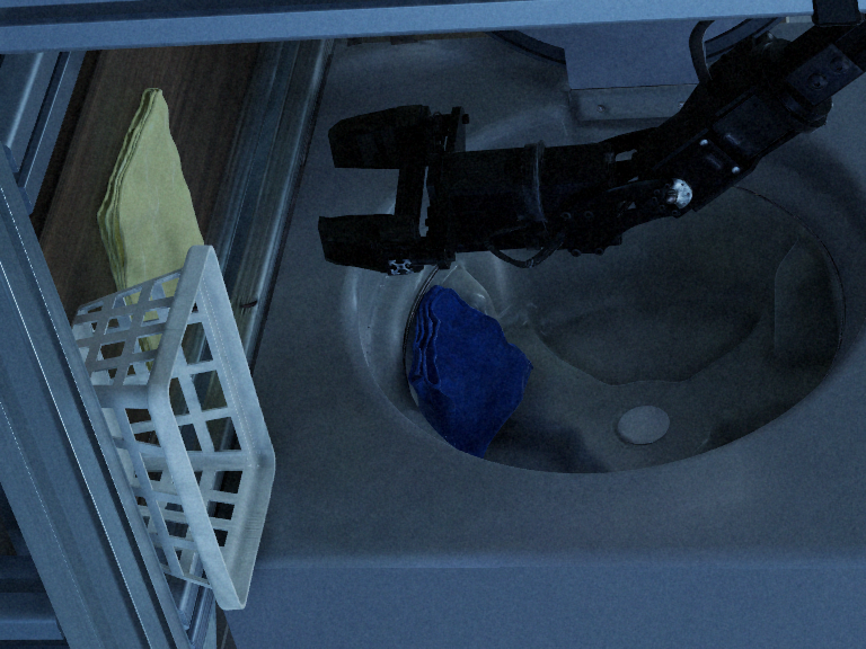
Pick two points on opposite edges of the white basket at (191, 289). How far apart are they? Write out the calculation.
Actual span ~ 16.0 cm
Opposite edges: (140, 282), (246, 600)
Span in pixels = sqrt((246 - 140)**2 + (600 - 282)**2) = 335 px
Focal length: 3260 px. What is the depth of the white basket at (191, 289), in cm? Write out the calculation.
Distance from the camera = focal length * actual span / span in pixels = 3260 * 16.0 / 335 = 155.7 cm
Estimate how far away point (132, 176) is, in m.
1.564
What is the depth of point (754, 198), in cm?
171.2
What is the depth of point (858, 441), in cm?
152.5
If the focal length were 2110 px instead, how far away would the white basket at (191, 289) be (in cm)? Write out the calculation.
Distance from the camera = focal length * actual span / span in pixels = 2110 * 16.0 / 335 = 100.8 cm
